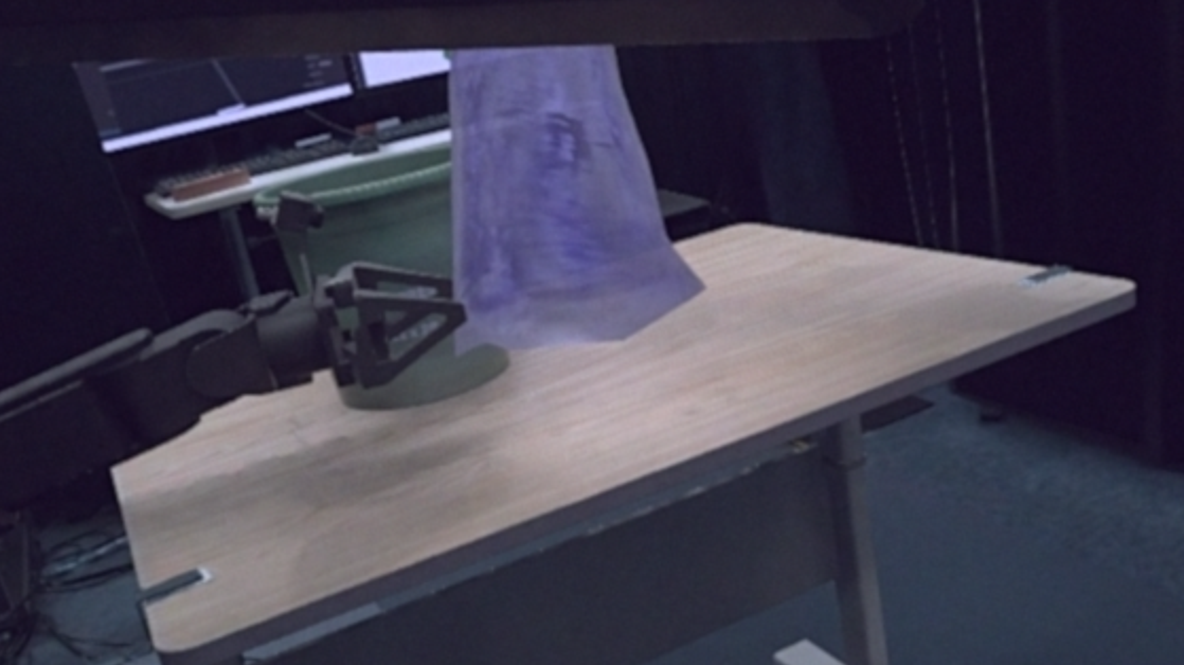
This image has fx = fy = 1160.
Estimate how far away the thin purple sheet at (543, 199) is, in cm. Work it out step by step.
Actual size ≈ 15.0 cm
Edge pixels: (451, 203), (656, 196)
Size in the image = √((656 − 451)² + (203 − 196)²) = 205 px
Distance = focal length × actual size / size in the image = 1160 × 15.0 / 205 = 84.9 cm
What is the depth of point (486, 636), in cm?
123.8
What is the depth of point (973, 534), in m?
1.898
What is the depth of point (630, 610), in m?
1.309
